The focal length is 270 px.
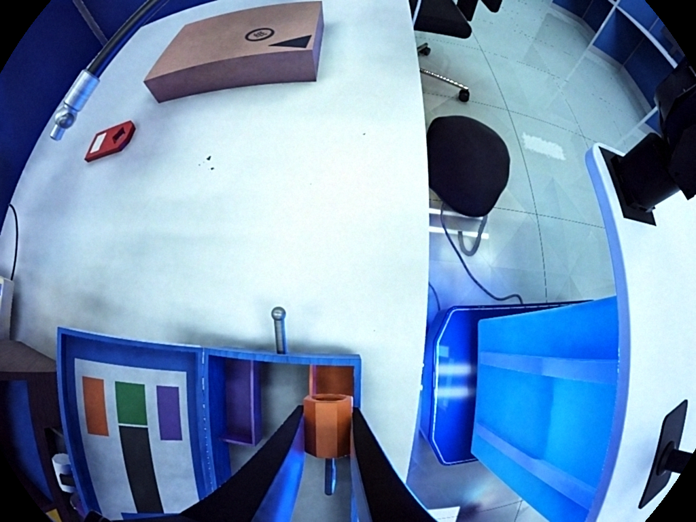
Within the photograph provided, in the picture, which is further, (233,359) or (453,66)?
(453,66)

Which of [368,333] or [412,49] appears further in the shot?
[412,49]

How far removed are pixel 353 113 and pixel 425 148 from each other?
0.188 ft

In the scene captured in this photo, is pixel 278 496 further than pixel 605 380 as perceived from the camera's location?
No

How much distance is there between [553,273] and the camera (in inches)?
35.46

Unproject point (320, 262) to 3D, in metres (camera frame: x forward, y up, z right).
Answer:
(0.148, -0.001, -0.015)

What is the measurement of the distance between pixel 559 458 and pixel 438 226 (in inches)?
32.34

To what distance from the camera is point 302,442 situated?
7.7cm

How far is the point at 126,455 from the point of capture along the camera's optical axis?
77 mm

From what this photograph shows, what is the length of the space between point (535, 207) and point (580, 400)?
951 mm

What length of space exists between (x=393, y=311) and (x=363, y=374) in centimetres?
3.7

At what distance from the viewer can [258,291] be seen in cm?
14.5

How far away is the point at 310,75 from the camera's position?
17.9cm

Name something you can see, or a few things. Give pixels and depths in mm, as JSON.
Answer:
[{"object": "red tag", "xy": [102, 141], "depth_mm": 175}, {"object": "brown carton", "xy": [292, 56], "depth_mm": 160}]

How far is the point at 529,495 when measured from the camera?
0.30 m

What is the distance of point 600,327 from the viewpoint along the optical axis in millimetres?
263

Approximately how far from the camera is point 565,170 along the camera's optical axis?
3.390ft

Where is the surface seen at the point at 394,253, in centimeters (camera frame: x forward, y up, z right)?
(14.9, 0.4, 2.6)
